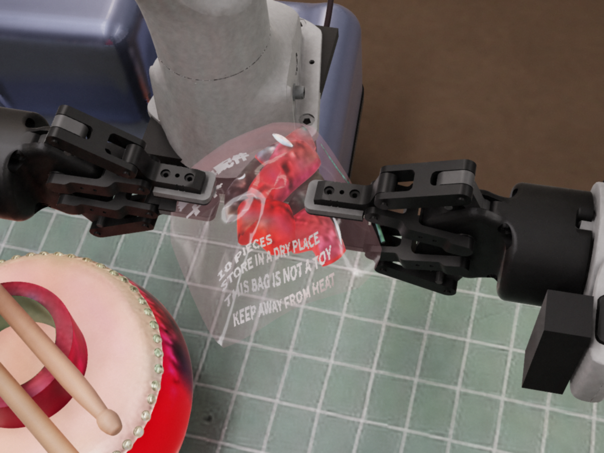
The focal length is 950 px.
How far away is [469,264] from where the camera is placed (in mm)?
598

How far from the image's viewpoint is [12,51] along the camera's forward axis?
3.609 ft

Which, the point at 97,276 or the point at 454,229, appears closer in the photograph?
the point at 454,229

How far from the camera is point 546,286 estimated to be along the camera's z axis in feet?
1.837

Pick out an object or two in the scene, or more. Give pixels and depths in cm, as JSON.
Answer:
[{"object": "wooden drumstick", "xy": [75, 377], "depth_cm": 67.4}]

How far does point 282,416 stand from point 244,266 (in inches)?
11.83

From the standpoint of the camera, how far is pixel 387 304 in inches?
35.27

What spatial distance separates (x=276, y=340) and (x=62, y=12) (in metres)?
0.468

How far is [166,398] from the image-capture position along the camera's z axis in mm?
753

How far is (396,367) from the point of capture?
2.834ft

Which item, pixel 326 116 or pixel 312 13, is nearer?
pixel 326 116

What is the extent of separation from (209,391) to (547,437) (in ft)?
0.991

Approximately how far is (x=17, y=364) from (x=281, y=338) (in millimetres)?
247

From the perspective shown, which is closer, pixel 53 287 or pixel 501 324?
pixel 53 287

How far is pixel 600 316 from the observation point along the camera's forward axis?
0.527 metres

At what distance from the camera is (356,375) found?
86.2 centimetres

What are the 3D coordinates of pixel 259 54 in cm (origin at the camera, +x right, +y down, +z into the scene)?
(-3.9, -15.7, 86.6)

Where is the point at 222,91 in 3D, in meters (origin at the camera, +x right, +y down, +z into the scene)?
(-0.074, -0.125, 0.874)
